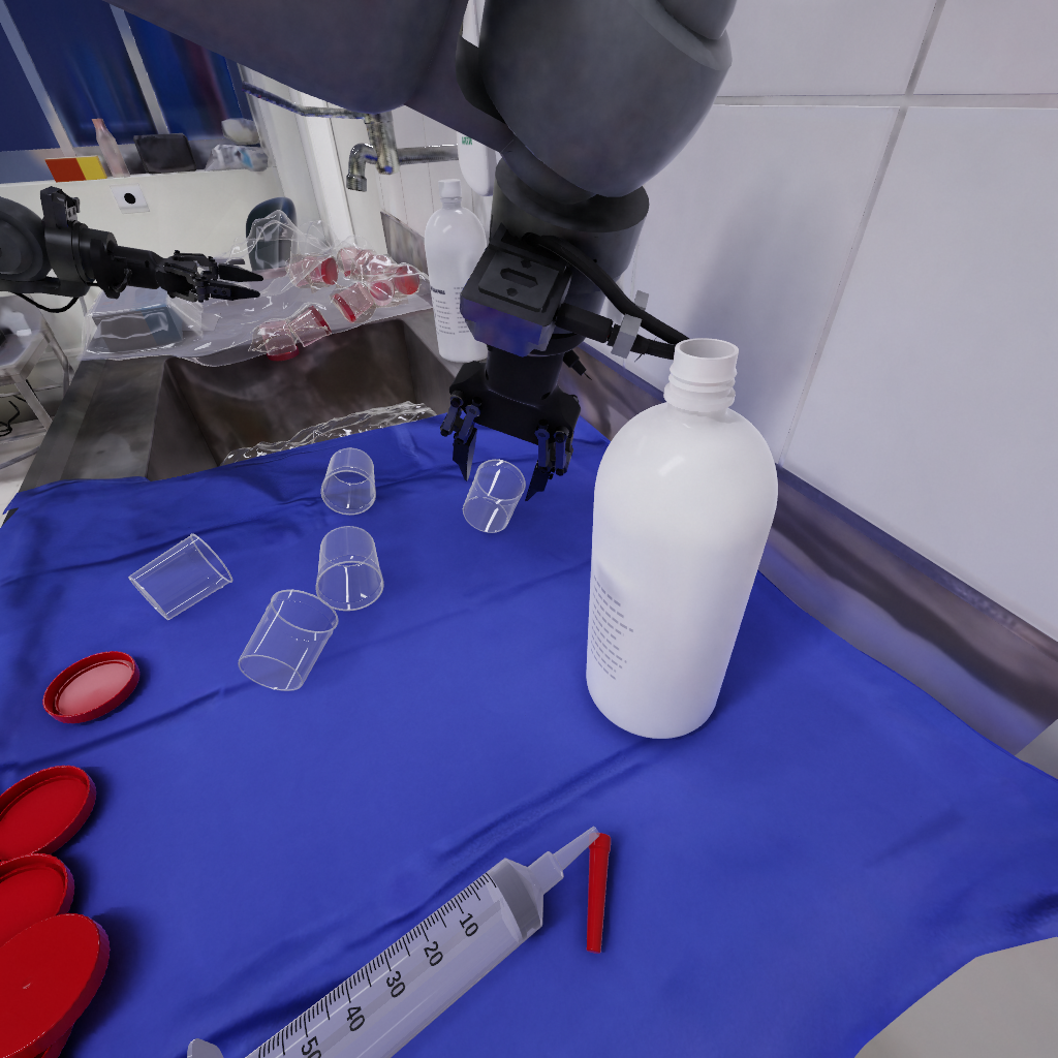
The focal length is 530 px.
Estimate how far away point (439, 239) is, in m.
0.698
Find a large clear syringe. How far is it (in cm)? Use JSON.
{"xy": [396, 993], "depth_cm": 20.3}
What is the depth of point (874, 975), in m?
0.233
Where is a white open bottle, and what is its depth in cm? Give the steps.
Location: (662, 592)
Edges: (594, 511), (759, 562)
Span in pixels = √((759 - 594)² + (562 - 511)²) = 173 px
Physical span ≈ 8.1 cm
Depth = focal length × physical span / span in pixels = 530 × 8.1 / 173 = 24.8 cm
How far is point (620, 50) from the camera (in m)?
0.171
